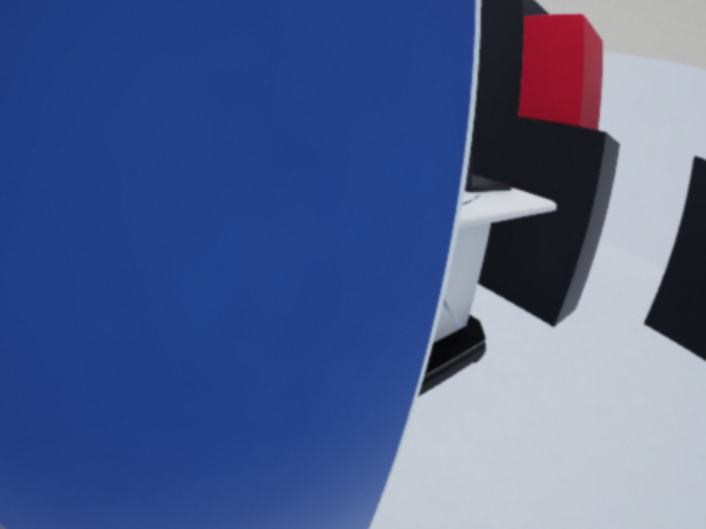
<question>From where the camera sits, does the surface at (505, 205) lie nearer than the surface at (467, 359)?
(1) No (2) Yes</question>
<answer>2</answer>
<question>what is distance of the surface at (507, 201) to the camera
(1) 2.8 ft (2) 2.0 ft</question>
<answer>1</answer>
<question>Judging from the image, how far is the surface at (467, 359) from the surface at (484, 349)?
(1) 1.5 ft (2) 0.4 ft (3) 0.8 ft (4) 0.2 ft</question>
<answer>2</answer>
